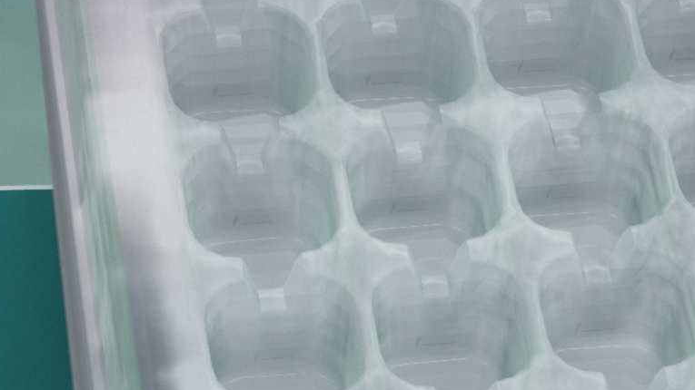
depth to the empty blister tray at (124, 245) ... 0.647 m
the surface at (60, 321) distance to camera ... 0.842 m
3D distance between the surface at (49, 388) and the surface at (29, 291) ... 0.027 m
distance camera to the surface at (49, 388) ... 0.831 m
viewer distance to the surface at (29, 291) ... 0.847 m
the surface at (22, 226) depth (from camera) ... 0.857 m
